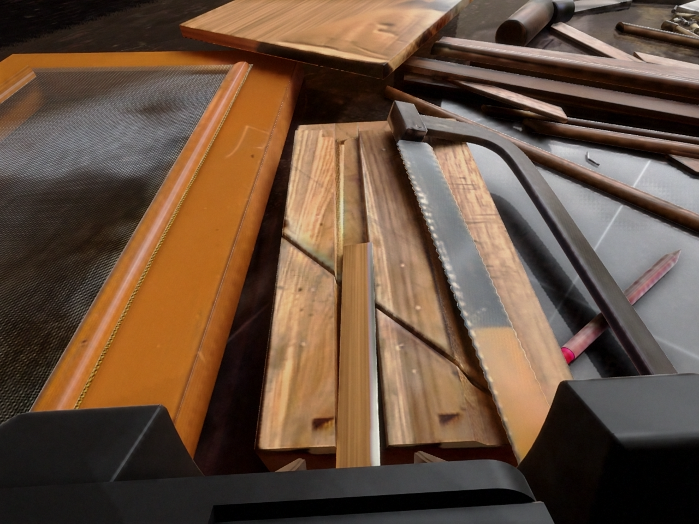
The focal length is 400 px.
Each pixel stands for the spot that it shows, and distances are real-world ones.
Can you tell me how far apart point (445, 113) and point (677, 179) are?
215mm

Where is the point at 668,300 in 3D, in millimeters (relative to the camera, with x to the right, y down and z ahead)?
(210, 25, 262)

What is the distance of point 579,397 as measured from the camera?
0.046m

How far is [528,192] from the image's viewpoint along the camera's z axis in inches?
11.85

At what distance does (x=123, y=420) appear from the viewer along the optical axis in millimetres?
46

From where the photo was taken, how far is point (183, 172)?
30.6 cm

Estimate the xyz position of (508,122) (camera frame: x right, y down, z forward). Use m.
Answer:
(0.166, -0.146, 0.416)

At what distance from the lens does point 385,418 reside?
6.98 inches

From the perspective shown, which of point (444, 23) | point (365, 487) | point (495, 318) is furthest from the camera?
point (444, 23)

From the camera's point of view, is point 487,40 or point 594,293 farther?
point 487,40

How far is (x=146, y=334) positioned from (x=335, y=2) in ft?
1.615

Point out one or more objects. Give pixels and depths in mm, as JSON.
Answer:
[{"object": "long wooden rod", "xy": [668, 212], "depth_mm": 309}, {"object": "pink pencil", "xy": [639, 285], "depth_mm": 259}, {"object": "grey hacksaw", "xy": [462, 251], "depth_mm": 235}, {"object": "long wooden strip", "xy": [526, 84], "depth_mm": 422}]

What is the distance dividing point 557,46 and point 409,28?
23.8cm

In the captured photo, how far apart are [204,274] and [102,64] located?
15.26 inches

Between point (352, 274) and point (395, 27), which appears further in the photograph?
point (395, 27)

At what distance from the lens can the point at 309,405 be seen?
0.179 meters

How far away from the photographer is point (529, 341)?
0.673 feet

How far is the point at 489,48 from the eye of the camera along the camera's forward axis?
44.9cm
